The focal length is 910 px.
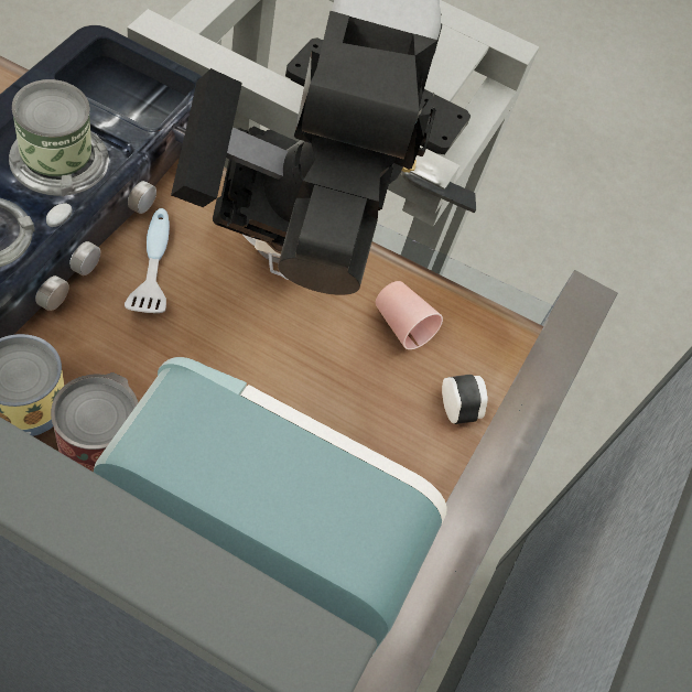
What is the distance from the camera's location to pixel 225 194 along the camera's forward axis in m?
0.69

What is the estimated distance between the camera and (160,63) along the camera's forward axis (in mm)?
911

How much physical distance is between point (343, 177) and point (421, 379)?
0.28m

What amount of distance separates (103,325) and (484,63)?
1.925 feet

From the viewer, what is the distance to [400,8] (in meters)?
0.54

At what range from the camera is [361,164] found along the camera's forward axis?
1.937 ft

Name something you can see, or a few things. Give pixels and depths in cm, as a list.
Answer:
- pink cup (402, 301): 81.2 cm

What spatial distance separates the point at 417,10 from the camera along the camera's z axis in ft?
1.79

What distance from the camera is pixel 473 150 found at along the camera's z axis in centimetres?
104.2

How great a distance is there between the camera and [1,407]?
0.68 metres

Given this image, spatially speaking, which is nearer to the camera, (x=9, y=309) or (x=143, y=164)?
(x=9, y=309)

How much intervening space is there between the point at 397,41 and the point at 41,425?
397mm

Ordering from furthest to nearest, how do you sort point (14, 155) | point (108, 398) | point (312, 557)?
point (14, 155), point (108, 398), point (312, 557)

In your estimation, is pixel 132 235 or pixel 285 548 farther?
pixel 132 235

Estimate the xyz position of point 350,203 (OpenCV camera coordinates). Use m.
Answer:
(0.003, -0.091, 0.583)

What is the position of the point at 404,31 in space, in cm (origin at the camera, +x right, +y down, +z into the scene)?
(3.5, -18.5, 54.4)

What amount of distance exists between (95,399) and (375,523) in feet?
0.79

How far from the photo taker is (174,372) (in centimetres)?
60.6
